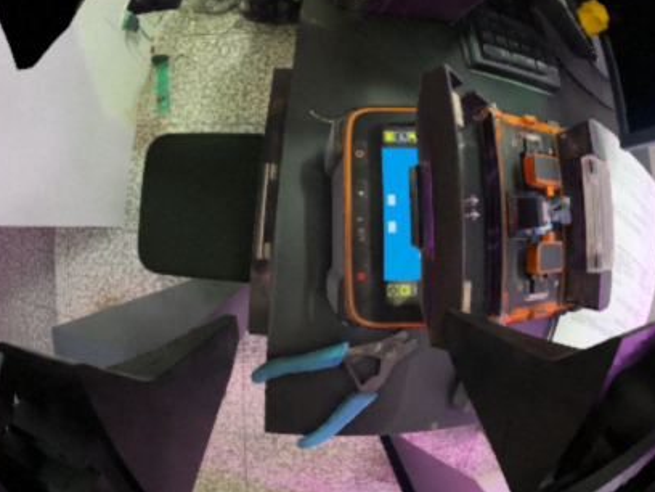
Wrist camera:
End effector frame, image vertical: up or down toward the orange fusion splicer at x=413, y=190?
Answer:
up
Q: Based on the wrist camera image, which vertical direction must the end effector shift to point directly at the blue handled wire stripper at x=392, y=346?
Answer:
down
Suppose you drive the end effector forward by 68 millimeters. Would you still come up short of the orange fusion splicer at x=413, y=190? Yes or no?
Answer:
No.
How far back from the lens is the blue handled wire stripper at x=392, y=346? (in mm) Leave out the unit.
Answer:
245
